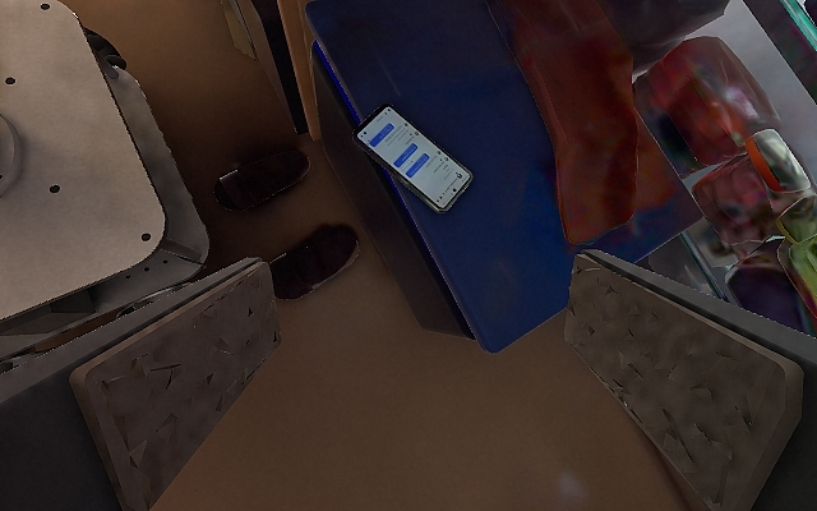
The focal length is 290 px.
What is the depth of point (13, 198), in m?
0.406
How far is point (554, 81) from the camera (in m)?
0.466
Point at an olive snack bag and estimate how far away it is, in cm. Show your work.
Location: (804, 216)
Edges: (793, 204), (812, 237)
Size in pixels = √((812 - 793)² + (237 - 204)²) = 38 px
Physical size ≈ 5.5 cm
Depth = focal length × physical size / size in pixels = 290 × 5.5 / 38 = 42.0 cm
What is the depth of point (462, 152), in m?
0.439
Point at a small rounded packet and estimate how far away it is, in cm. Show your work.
Location: (767, 157)
Edges: (756, 133), (793, 191)
Size in pixels = √((793 - 756)² + (191 - 133)²) = 69 px
Physical size ≈ 10.7 cm
Depth = focal length × physical size / size in pixels = 290 × 10.7 / 69 = 45.0 cm
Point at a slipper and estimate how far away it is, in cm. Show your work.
Location: (252, 182)
Edges: (217, 200), (306, 155)
Size in pixels = √((306 - 217)² + (200 - 155)²) = 100 px
Physical size ≈ 24.7 cm
Depth = focal length × physical size / size in pixels = 290 × 24.7 / 100 = 71.6 cm
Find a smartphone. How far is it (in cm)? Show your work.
Location: (411, 167)
Edges: (366, 118), (458, 196)
Size in pixels = √((458 - 366)² + (196 - 118)²) = 121 px
Physical size ≈ 17.0 cm
Depth = focal length × physical size / size in pixels = 290 × 17.0 / 121 = 40.7 cm
